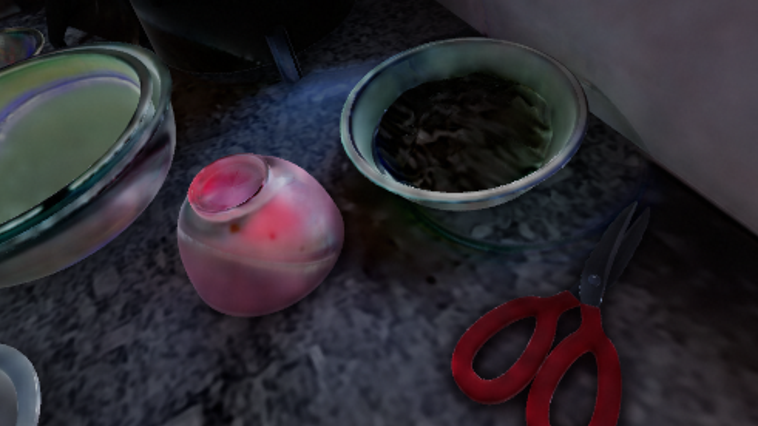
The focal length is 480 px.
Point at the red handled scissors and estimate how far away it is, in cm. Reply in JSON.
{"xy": [551, 307], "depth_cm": 30.1}
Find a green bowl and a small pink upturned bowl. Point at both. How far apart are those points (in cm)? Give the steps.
Green bowl: at (392, 76), depth ≈ 43.0 cm
Small pink upturned bowl: at (270, 263), depth ≈ 31.8 cm
Difference across the image ≈ 16.3 cm
Depth difference = 43.0 - 31.8 = 11.2 cm
Total distance = sqrt(difference across the image^2 + depth difference^2) = sqrt(16.3^2 + 11.2^2) = 19.8 cm
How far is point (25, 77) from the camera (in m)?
0.462
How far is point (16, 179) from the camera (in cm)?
46.1
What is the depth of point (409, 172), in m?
0.386
